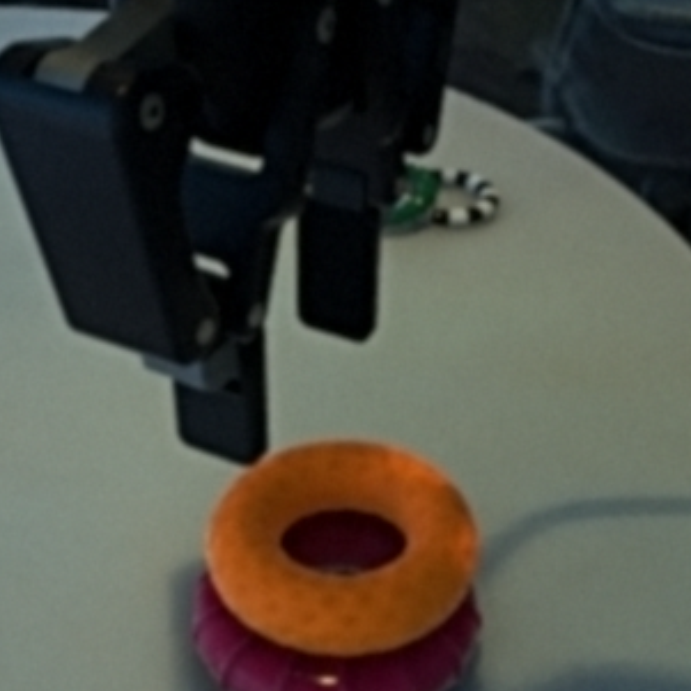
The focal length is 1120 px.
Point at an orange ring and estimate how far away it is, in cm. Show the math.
Pixel: (267, 588)
Endpoints: (207, 547), (479, 547)
Apparent size = 479 - 207 = 272 px
True size ~ 8.6 cm
Depth = focal length * true size / apparent size = 1120 * 8.6 / 272 = 35.4 cm
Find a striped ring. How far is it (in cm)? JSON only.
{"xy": [474, 212], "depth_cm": 61.1}
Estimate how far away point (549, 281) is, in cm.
57.1
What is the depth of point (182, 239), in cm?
19.2
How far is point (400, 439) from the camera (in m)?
0.464
